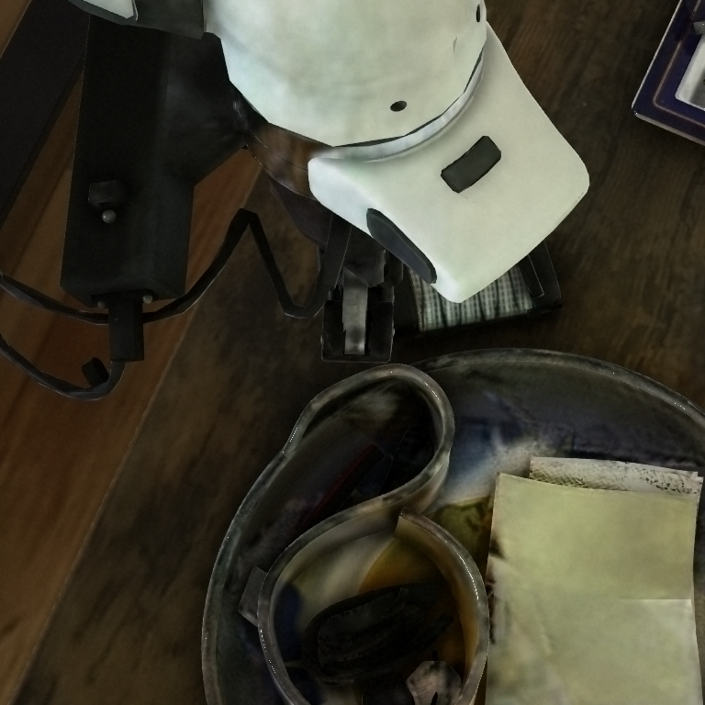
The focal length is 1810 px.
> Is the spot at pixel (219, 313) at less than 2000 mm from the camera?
Yes
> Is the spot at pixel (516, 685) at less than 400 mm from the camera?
No
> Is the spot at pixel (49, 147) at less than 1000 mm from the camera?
No
